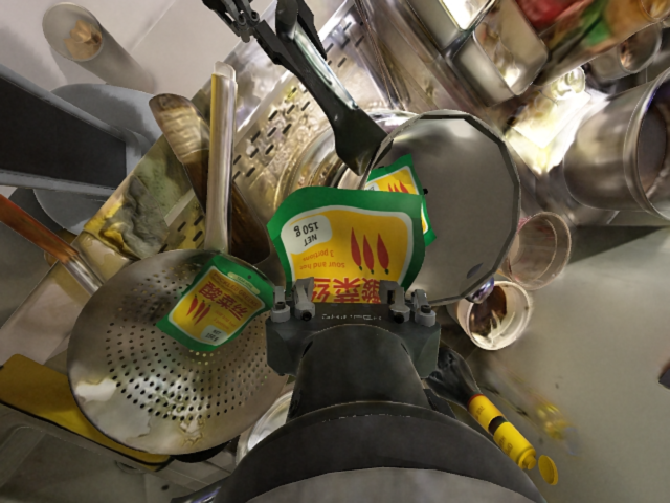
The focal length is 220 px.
nearer to lens (the surface at column 52, row 28 / the dark sauce bottle at column 450, row 372) - The dark sauce bottle at column 450, row 372.
nearer of the surface at column 19, row 356 and the surface at column 43, row 489 - The surface at column 19, row 356.
less depth (the surface at column 655, row 144 vs the surface at column 108, row 406) - The surface at column 108, row 406.
distance camera to the steel strainer at column 84, row 363 - 31.7 cm.
the utensil at column 9, row 214 range from camera - 29.9 cm.
